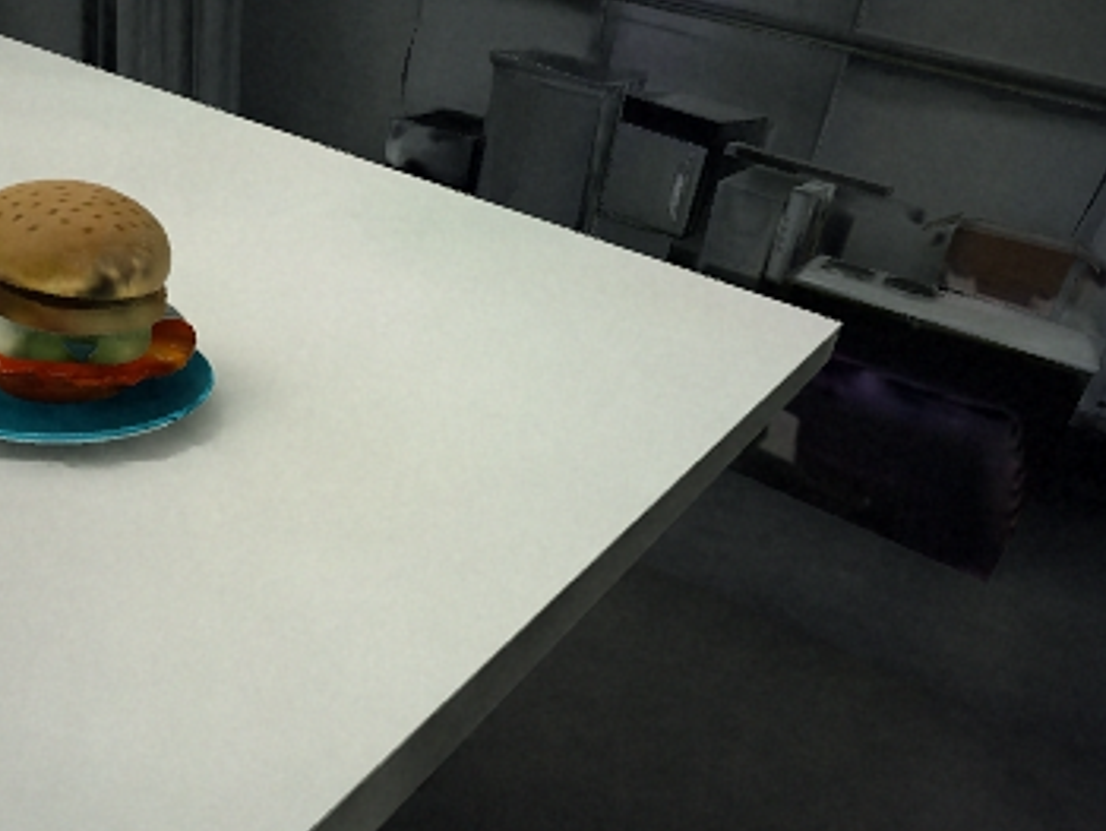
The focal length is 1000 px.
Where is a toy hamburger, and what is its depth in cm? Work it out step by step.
Location: (20, 308)
Opposite edges: (67, 180), (67, 403)
Size in pixels = 403 − 180 = 223 px
Actual size ≈ 7.5 cm
Depth = focal length × actual size / size in pixels = 1000 × 7.5 / 223 = 33.6 cm
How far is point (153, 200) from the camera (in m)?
0.578
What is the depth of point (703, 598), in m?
1.743
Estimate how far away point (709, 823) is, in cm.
128.3
